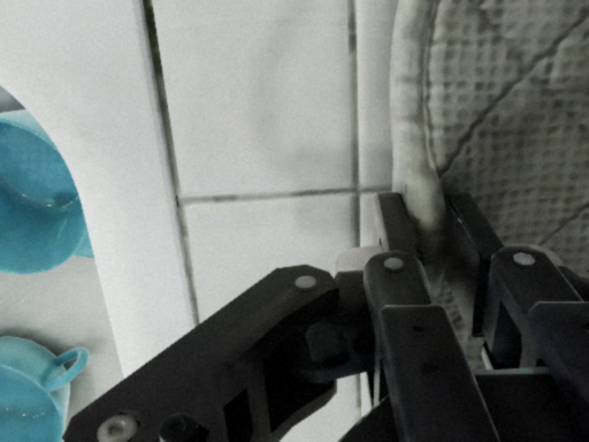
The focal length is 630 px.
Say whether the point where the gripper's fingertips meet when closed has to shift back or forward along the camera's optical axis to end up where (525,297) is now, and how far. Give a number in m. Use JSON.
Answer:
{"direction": "back", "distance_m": 0.059}

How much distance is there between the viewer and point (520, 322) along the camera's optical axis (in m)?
0.111

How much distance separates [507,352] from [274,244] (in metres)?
0.094

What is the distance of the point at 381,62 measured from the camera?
180mm

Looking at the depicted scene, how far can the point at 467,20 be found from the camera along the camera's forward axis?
16.2cm

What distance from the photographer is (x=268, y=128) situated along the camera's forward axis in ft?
0.621

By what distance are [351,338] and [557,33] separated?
10.0 cm

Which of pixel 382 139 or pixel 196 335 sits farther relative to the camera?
pixel 382 139

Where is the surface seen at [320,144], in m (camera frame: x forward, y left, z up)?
(0.191, -0.008, 0.023)

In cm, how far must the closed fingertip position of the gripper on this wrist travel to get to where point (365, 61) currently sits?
5.0

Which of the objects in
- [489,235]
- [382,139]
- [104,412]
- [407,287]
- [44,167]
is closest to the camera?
[104,412]

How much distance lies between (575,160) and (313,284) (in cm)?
10.2

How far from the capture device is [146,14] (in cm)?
17.6

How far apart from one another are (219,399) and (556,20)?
13.1cm

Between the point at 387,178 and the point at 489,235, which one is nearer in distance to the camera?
the point at 489,235

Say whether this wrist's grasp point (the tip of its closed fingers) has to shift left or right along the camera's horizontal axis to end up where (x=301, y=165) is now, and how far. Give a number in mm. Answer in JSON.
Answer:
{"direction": "left", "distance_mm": 32}

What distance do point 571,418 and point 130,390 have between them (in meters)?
0.064

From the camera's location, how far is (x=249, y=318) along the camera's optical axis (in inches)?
4.38

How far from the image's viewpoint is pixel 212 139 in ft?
0.626

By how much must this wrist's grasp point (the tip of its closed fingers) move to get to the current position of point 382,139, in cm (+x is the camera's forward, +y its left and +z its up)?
(1.9, 0.7, 2.6)

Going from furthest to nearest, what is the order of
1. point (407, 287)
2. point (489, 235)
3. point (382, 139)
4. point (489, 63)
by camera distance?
point (382, 139)
point (489, 63)
point (489, 235)
point (407, 287)

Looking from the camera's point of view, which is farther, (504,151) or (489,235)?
(504,151)

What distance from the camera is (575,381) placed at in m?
0.088

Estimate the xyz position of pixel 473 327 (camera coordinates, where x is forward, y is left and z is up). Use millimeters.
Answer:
(141, -40, -24)

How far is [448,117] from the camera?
0.545 ft

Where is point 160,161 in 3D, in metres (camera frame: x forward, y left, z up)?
(0.192, 0.041, 0.018)
